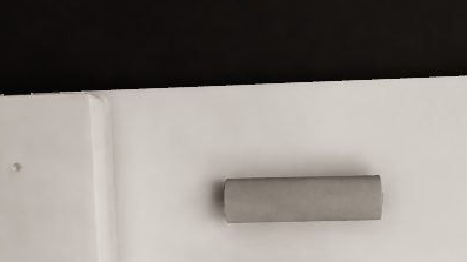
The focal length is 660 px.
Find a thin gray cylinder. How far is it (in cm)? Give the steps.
Pixel: (278, 199)
Endpoints: (223, 200), (383, 197)
Apparent size = sqrt((383 - 223)^2 + (200 - 197)^2) = 160 px
Real size ≈ 5.0 cm
Distance = focal length * real size / apparent size = 660 * 5.0 / 160 = 20.6 cm
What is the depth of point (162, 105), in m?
0.219
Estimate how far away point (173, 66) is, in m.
0.226
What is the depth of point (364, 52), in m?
0.227
